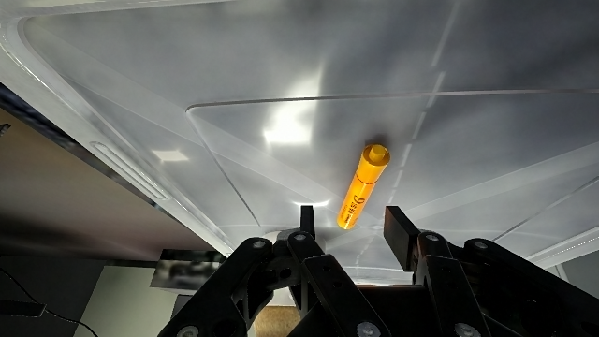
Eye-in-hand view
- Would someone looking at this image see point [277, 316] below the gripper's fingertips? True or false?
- True.
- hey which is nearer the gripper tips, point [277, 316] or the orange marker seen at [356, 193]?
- The orange marker seen at [356, 193] is the closer one.
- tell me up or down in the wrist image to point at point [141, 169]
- Move the hand up.
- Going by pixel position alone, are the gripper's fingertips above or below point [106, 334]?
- The gripper's fingertips appear above point [106, 334] in the image.
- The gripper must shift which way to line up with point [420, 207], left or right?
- The answer is right.
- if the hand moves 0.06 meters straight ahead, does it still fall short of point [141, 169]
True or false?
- False
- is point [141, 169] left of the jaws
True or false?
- True
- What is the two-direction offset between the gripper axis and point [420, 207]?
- In the gripper's frame, pointing the fingers straight at point [420, 207] calls for a shift of 0.086 meters right and 0.028 meters down.
